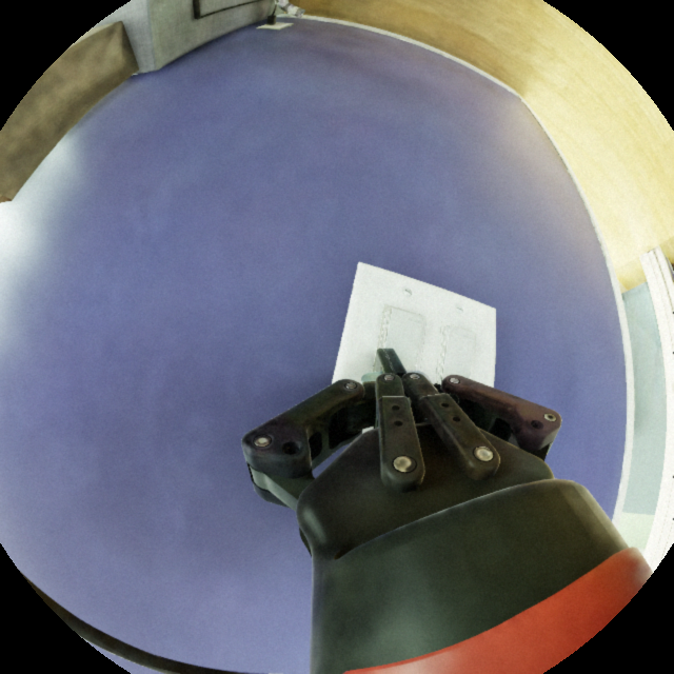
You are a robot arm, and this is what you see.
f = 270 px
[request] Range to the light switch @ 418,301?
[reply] ~0.193 meters
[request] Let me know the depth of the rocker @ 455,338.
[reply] ~0.187 meters
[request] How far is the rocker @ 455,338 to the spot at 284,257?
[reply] ~0.138 meters
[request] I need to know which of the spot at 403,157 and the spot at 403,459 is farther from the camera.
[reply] The spot at 403,157
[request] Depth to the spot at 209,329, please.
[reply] ~0.165 meters
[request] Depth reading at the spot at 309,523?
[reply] ~0.057 meters
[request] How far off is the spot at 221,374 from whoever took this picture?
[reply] ~0.159 meters
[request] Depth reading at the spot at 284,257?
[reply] ~0.189 meters
